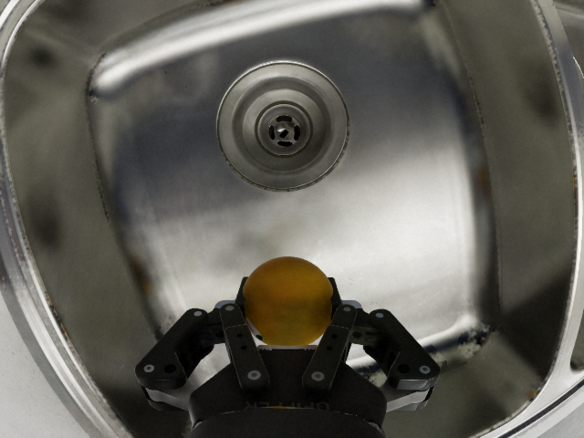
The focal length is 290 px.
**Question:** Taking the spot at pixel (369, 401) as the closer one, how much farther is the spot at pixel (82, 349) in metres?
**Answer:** 0.054 metres

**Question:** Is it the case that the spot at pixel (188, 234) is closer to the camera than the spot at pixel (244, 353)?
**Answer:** No

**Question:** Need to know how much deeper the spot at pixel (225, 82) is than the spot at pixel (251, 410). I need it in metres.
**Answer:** 0.158 metres

